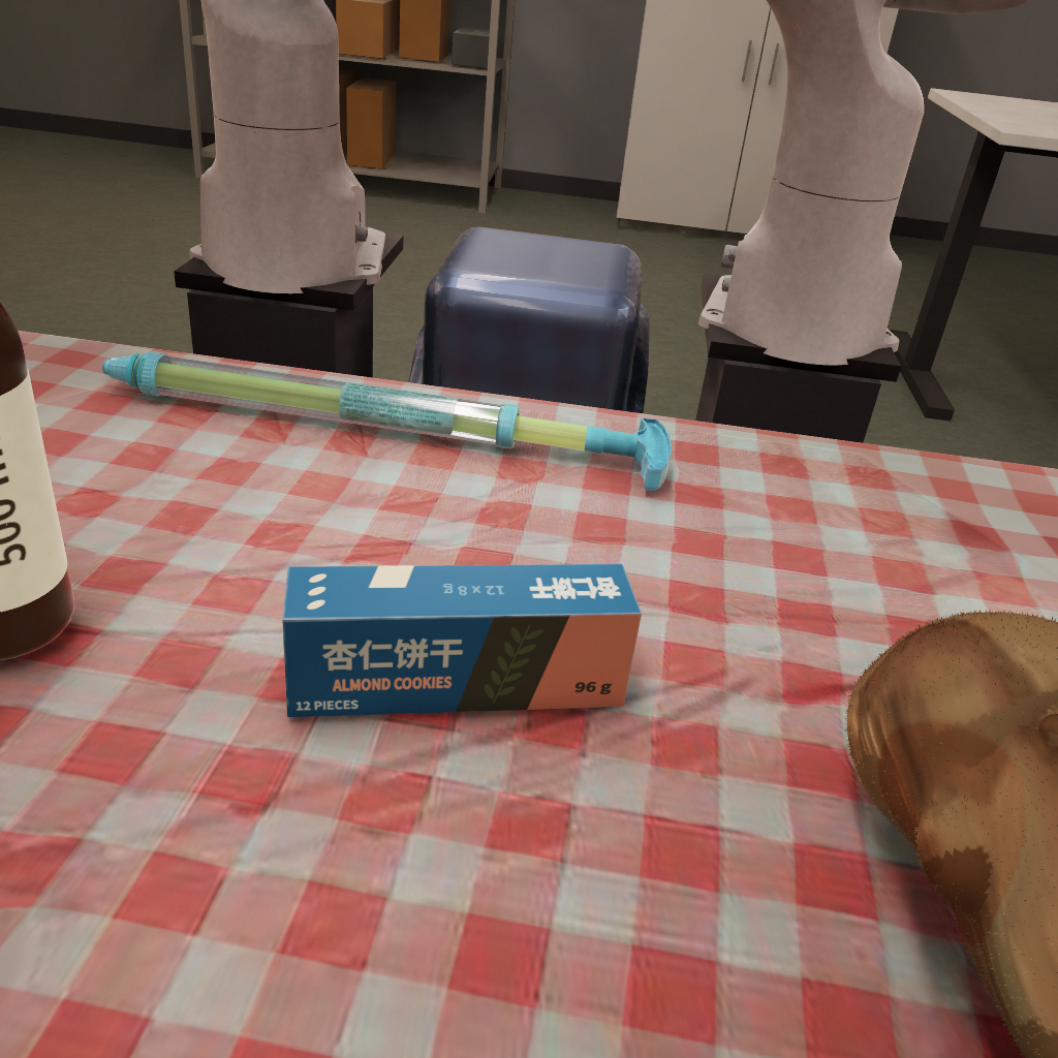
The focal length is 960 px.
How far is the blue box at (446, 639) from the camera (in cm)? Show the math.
Real size ≈ 16.0 cm
Opposite edges: (283, 641), (637, 638)
Size in the image = √((637 − 283)² + (641 − 638)²) = 354 px
Depth = focal length × real size / size in the image = 960 × 16.0 / 354 = 43.4 cm
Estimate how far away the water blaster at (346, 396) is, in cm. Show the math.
Real size ≈ 38.8 cm
Opposite edges: (132, 355), (670, 458)
Size in the image = √((670 − 132)² + (458 − 355)²) = 548 px
Depth = focal length × real size / size in the image = 960 × 38.8 / 548 = 68.0 cm
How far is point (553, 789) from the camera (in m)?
0.43
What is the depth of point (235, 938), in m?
0.35
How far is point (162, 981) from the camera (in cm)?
33.6
